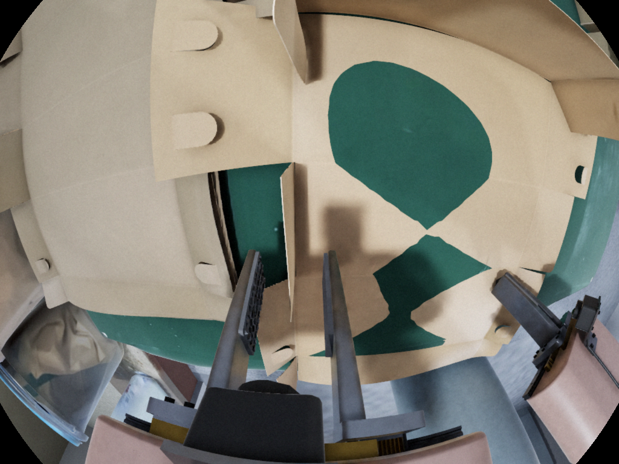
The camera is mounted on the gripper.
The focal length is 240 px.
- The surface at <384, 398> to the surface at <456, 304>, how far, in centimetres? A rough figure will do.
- That's roughly 82 cm.
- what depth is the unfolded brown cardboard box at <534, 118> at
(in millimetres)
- Roughly 134 mm from the viewpoint.
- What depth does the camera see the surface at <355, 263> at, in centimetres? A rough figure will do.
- Roughly 19 cm.
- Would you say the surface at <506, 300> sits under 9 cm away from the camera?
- No
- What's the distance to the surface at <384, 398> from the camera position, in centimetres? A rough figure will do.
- Roughly 77 cm from the viewpoint.
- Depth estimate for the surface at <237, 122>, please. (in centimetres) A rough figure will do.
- Estimated at 13 cm.
